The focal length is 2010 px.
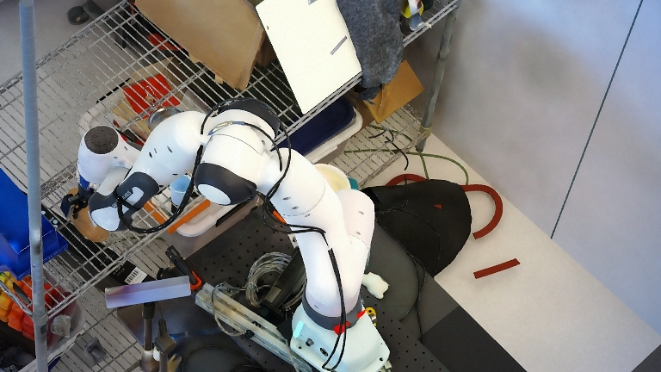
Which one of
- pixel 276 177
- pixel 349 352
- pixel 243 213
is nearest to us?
pixel 276 177

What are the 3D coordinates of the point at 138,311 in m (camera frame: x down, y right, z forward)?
(0.271, -0.415, 4.360)

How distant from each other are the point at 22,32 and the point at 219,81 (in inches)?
50.38

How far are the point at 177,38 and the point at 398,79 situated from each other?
0.724 metres

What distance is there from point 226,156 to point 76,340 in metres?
1.323

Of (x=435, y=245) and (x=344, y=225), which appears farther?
(x=435, y=245)

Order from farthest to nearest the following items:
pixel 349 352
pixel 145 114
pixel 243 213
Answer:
pixel 243 213 > pixel 145 114 > pixel 349 352

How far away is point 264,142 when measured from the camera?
3839 mm

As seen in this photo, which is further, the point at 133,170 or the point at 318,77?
the point at 318,77

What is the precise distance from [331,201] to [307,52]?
863 millimetres

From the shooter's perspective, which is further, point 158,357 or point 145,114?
point 145,114

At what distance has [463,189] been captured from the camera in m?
5.460

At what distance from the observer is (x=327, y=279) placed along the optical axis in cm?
393.9

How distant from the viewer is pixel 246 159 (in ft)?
12.483

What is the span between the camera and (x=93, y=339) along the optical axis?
16.270 feet

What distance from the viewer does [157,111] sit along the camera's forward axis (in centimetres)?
464.7

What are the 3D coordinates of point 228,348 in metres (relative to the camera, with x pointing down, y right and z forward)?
(0.349, -0.219, 4.331)

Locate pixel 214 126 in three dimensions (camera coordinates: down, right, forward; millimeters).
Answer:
(-115, -222, 3859)

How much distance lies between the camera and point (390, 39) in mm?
4801

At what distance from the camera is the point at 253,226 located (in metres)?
4.502

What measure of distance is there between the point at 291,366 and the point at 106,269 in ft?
1.565

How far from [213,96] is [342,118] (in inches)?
13.39

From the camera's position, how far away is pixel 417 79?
5281 mm
